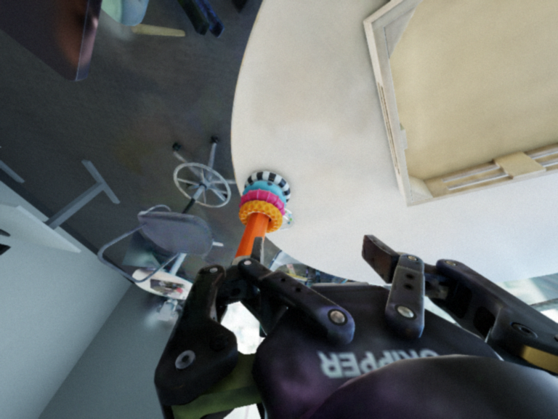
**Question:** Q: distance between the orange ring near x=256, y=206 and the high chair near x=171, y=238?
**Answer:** about 130.6 centimeters

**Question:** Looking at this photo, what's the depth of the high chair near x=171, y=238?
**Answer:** about 136.7 centimeters

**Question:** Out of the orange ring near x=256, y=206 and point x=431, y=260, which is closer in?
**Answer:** the orange ring near x=256, y=206

